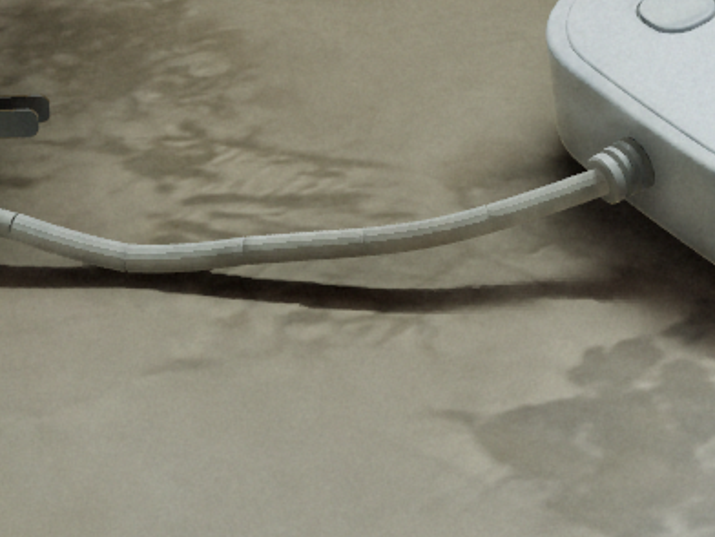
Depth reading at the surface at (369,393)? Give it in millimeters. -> 730
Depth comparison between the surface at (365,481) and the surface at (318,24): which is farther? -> surface at (318,24)
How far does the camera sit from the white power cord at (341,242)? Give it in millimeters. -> 752
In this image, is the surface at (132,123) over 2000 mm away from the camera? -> no
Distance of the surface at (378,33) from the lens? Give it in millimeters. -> 830
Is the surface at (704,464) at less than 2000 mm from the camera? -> yes
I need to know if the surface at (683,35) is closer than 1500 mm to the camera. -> yes
